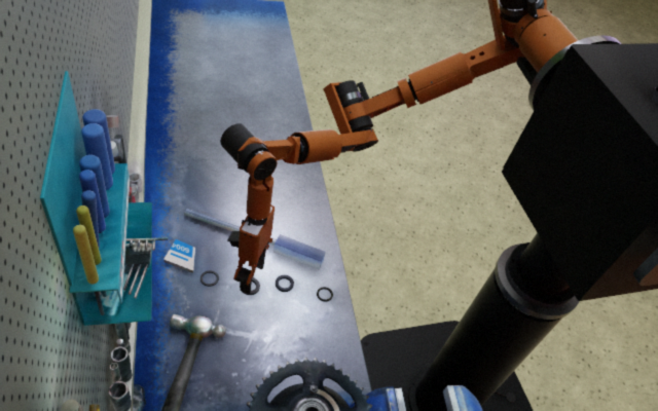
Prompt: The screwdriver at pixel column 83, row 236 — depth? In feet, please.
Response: About 1.9 ft.

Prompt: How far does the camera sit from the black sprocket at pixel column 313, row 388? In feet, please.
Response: About 2.9 ft.

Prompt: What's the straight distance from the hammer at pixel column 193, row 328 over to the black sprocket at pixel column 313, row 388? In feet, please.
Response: About 1.1 ft.

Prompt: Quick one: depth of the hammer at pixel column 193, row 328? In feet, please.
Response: About 3.7 ft.

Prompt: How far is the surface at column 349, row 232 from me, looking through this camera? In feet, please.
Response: About 7.9 ft.

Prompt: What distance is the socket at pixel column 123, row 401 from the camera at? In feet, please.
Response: About 2.8 ft.

